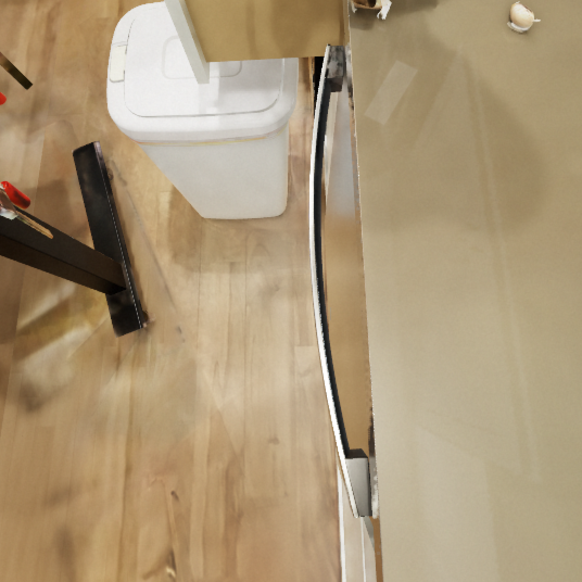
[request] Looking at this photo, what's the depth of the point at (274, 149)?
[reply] Approximately 888 millimetres
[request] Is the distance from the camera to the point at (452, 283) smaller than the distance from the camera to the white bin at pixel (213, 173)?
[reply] Yes
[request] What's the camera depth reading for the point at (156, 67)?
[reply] Approximately 786 millimetres
